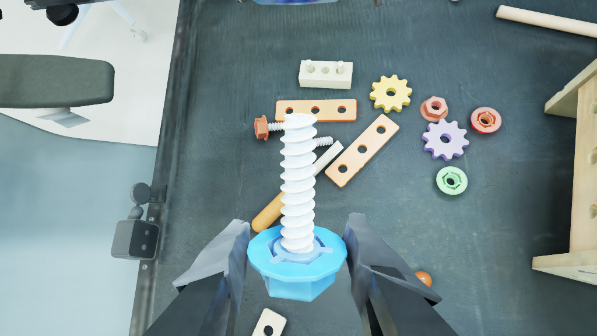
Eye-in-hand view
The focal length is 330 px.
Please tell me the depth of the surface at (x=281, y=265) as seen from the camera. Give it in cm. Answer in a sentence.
From the viewpoint of this photo, the surface at (x=281, y=265) is 10.3 cm away.
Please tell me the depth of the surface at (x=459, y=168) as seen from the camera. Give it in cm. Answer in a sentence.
From the viewpoint of this photo, the surface at (x=459, y=168) is 40.2 cm away.
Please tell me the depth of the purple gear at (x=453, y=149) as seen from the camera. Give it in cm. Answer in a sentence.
From the viewpoint of this photo, the purple gear at (x=453, y=149) is 40.0 cm away.
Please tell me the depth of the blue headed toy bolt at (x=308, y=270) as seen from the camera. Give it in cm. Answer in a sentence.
From the viewpoint of this photo, the blue headed toy bolt at (x=308, y=270) is 10.1 cm away.
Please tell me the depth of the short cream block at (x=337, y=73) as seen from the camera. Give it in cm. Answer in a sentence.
From the viewpoint of this photo, the short cream block at (x=337, y=73) is 45.5 cm away.
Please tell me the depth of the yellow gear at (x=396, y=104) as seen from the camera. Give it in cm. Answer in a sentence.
From the viewpoint of this photo, the yellow gear at (x=396, y=104) is 42.9 cm away.
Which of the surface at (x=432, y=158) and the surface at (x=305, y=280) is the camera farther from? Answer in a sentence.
Between the surface at (x=432, y=158) and the surface at (x=305, y=280), the object deeper in the scene is the surface at (x=432, y=158).
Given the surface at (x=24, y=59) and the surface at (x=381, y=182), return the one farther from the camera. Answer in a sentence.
Out of the surface at (x=24, y=59) and the surface at (x=381, y=182), the one further from the camera is the surface at (x=24, y=59).
